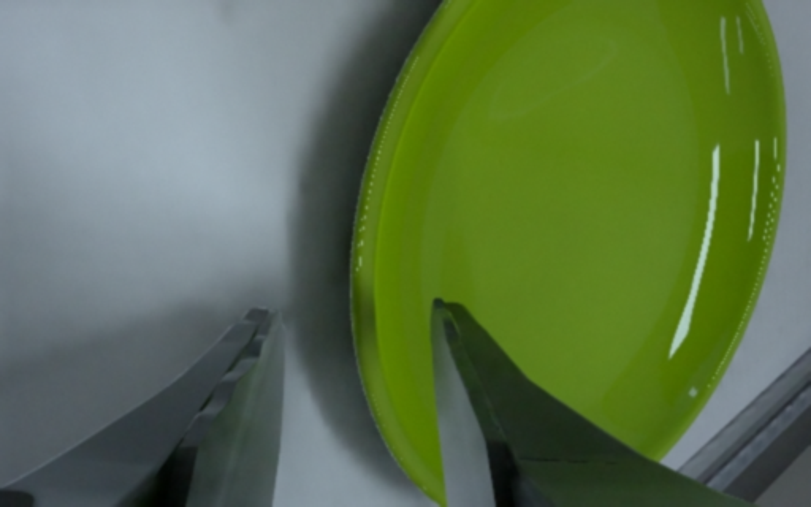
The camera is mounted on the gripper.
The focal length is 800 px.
Distance between end-effector fingertips and the point at (582, 149)? (in inches) A rough figure will do. Say it as you would aloud. three inches
left/right distance from the fingertips to the point at (95, 241)
(in inches) A rough figure will do. Say it as you would aloud. two inches to the left
Which way to the point at (672, 436) from the tool tip, left or right? right
